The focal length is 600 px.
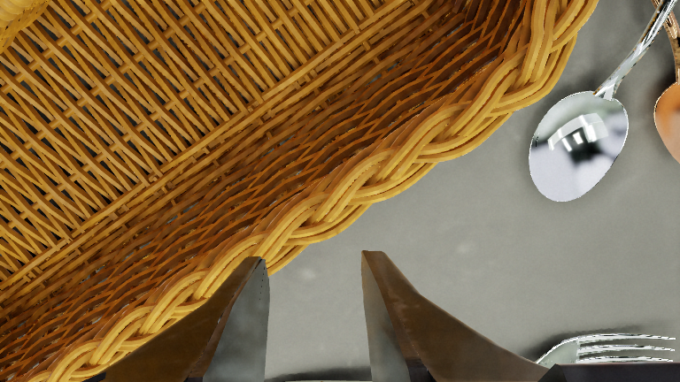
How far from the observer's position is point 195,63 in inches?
8.36

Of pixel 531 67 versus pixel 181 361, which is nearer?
pixel 181 361

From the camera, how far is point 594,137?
0.231 metres

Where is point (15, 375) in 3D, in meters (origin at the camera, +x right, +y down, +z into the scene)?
(-0.126, 0.072, 0.235)

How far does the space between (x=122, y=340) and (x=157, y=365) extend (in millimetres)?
131

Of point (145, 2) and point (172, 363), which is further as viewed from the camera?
point (145, 2)

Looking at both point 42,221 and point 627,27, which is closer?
point 627,27

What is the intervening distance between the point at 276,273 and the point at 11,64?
0.129 meters

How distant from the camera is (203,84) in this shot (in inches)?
8.59

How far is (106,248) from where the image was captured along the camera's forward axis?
0.242 meters

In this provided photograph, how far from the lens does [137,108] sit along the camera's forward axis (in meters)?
0.220

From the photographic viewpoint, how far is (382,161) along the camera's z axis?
176mm

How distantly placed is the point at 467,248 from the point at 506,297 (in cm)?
3.3

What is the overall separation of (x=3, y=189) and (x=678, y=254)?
28.3cm

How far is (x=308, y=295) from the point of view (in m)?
0.268

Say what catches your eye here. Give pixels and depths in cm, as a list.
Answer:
- silver spoon (567, 139): 23.4 cm
- brown wicker divided basket (541, 60): 15.9 cm
- silver fork (565, 348): 28.0 cm

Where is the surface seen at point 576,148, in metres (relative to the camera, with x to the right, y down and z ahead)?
(0.092, -0.016, 0.235)

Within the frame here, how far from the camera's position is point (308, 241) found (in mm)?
183
